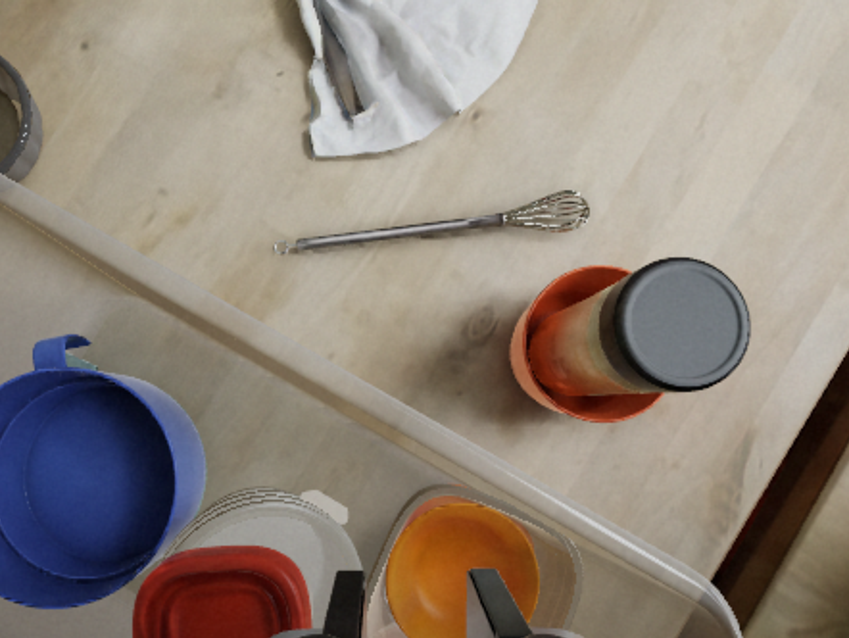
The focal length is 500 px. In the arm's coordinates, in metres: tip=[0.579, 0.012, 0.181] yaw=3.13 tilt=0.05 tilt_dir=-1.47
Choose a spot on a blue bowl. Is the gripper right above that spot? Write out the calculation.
Blue bowl: at (41, 537)
Spot straight below the gripper: (401, 520)
Offset right in the image ≈ -0.188 m
Offset up in the image ≈ -0.017 m
Image right, in the arm's axes = (cos(yaw), sin(yaw)) = (cos(3.13), sin(3.13)) = (-1.000, 0.012)
Image up, in the arm's axes = (-sin(yaw), cos(yaw)) = (-0.012, -1.000)
Move = offset right × image right + offset up × image up = -0.188 × (-1.000, 0.012) + (-0.017) × (-0.012, -1.000) = (0.188, 0.015) m
Target = tip + move = (0.579, 0.012) + (0.188, 0.015) = (0.767, 0.027) m
Distance to move = √(0.188² + 0.015²) = 0.189 m
Lined up (within 0.02 m)? 0.189 ≥ 0.02, so no
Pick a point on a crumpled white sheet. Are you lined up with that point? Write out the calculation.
Crumpled white sheet: at (402, 77)
Spot straight below the gripper: (401, 520)
Offset right in the image ≈ 0.002 m
Offset up in the image ≈ 0.242 m
Image right, in the arm's axes = (cos(yaw), sin(yaw)) = (cos(3.13), sin(3.13)) = (-1.000, 0.012)
Image up, in the arm's axes = (-sin(yaw), cos(yaw)) = (-0.012, -1.000)
Move = offset right × image right + offset up × image up = 0.002 × (-1.000, 0.012) + 0.242 × (-0.012, -1.000) = (-0.005, -0.242) m
Target = tip + move = (0.579, 0.012) + (-0.005, -0.242) = (0.574, -0.230) m
Distance to move = √((-0.005)² + (-0.242)²) = 0.242 m
Lined up (within 0.02 m)? 0.242 ≥ 0.02, so no
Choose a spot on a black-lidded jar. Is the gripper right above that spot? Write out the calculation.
Black-lidded jar: at (556, 346)
Spot straight below the gripper: (401, 520)
Offset right in the image ≈ 0.073 m
Offset up in the image ≈ 0.080 m
Image right, in the arm's axes = (cos(yaw), sin(yaw)) = (cos(3.13), sin(3.13)) = (-1.000, 0.012)
Image up, in the arm's axes = (-sin(yaw), cos(yaw)) = (-0.012, -1.000)
Move = offset right × image right + offset up × image up = 0.073 × (-1.000, 0.012) + 0.080 × (-0.012, -1.000) = (-0.074, -0.079) m
Target = tip + move = (0.579, 0.012) + (-0.074, -0.079) = (0.505, -0.067) m
Distance to move = √((-0.074)² + (-0.079)²) = 0.108 m
Lined up (within 0.02 m)? 0.108 ≥ 0.02, so no
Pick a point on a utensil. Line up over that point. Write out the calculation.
Utensil: at (344, 85)
Spot straight below the gripper: (401, 520)
Offset right in the image ≈ -0.032 m
Offset up in the image ≈ 0.238 m
Image right, in the arm's axes = (cos(yaw), sin(yaw)) = (cos(3.13), sin(3.13)) = (-1.000, 0.012)
Image up, in the arm's axes = (-sin(yaw), cos(yaw)) = (-0.012, -1.000)
Move = offset right × image right + offset up × image up = -0.032 × (-1.000, 0.012) + 0.238 × (-0.012, -1.000) = (0.029, -0.238) m
Target = tip + move = (0.579, 0.012) + (0.029, -0.238) = (0.608, -0.226) m
Distance to move = √(0.029² + (-0.238)²) = 0.240 m
Lined up before the move (within 0.02 m)? 0.240 ≥ 0.02, so no
